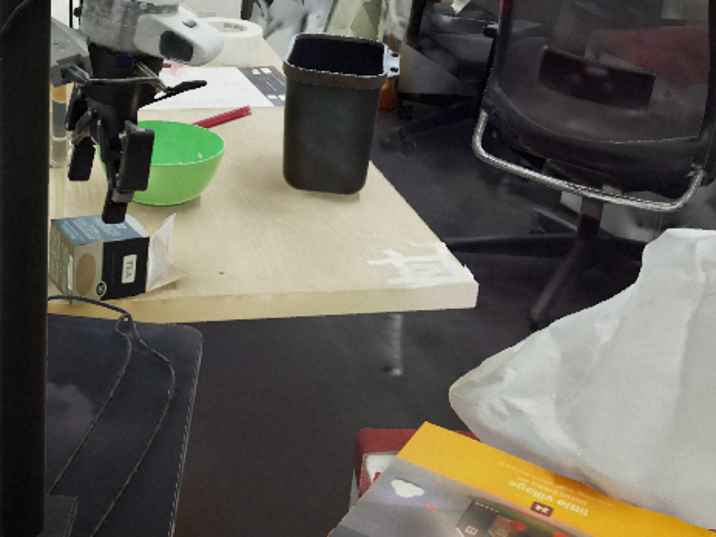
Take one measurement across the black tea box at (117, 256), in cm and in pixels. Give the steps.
Actual size ≈ 12.5 cm
Edge pixels: (49, 258), (170, 256)
Size in pixels = √((170 − 49)² + (258 − 256)²) = 121 px
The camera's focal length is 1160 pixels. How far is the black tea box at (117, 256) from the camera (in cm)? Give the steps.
Distance = focal length × actual size / size in pixels = 1160 × 12.5 / 121 = 119.8 cm
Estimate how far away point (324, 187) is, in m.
1.44
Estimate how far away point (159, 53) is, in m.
1.04
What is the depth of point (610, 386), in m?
1.14
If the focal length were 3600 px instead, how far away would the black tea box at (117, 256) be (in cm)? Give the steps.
Distance = focal length × actual size / size in pixels = 3600 × 12.5 / 121 = 371.9 cm
